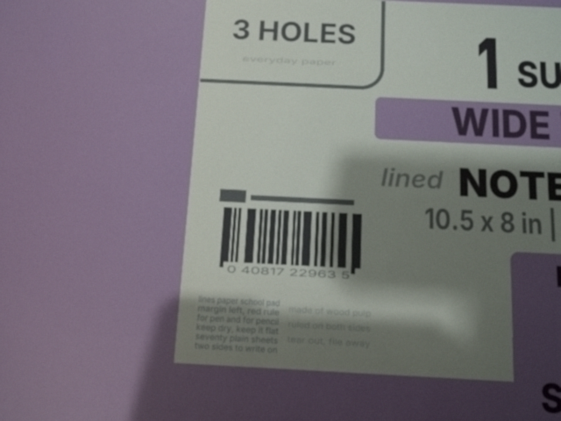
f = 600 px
the spot at pixel (357, 251) camera distance:
0.14 m
viewer distance to the spot at pixel (370, 177):
0.14 m
the spot at pixel (524, 59) depth estimate:
0.15 m
